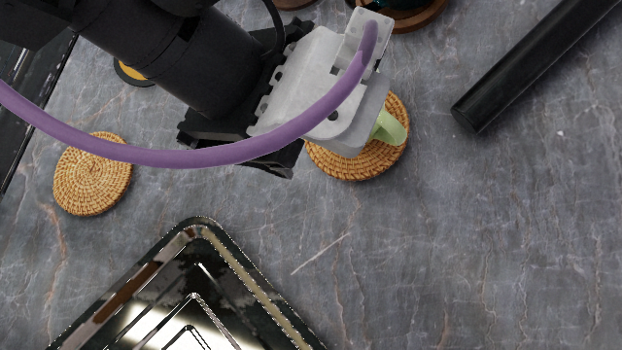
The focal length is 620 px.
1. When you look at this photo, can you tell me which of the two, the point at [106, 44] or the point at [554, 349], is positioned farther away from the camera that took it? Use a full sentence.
Between the point at [106, 44] and the point at [554, 349], the more distant from the lens is the point at [554, 349].
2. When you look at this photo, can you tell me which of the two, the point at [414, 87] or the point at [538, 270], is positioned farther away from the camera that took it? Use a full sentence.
Between the point at [414, 87] and the point at [538, 270], the more distant from the lens is the point at [414, 87].
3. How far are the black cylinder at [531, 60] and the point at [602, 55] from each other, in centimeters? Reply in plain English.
Straight-line distance, the black cylinder at [531, 60] to the point at [602, 55]: 8.0cm.
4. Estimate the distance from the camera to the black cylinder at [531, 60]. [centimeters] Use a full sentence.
The distance from the camera to the black cylinder at [531, 60] is 56.9cm.
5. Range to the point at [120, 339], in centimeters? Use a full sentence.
In this image, the depth of the point at [120, 339] is roughly 62.0cm.
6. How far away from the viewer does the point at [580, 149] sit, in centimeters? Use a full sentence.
Along the camera's viewing axis, the point at [580, 149] is 56.8cm out.
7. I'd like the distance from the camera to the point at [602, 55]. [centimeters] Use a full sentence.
Looking through the camera, the point at [602, 55] is about 59.2cm away.
